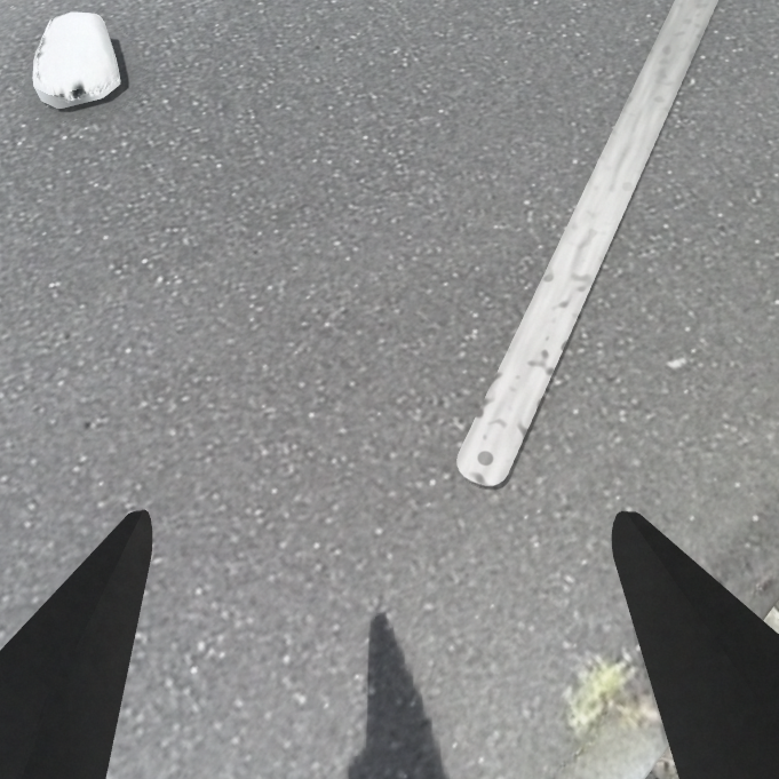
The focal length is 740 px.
How close are the fingertips to the surface at (649, 106), distance-wise?
Answer:
20.1 cm.
How far should you strafe to line up with the long flat whitish strip near (546, 318)?
Answer:
Right: 5.2 cm.
need to line the fingers up with the surface at (680, 1), which way, left or right?
Answer:
Right.
how far r the fingers from the surface at (669, 102)
Answer:
20.5 cm.
How far ahead along the tool axis is the long flat whitish strip near (546, 318) from the TCP?
Answer:
11.0 cm.
If the end effector travels 10 cm straight along where it's pointed, does it stop short of the surface at (680, 1)?
Answer:
Yes.
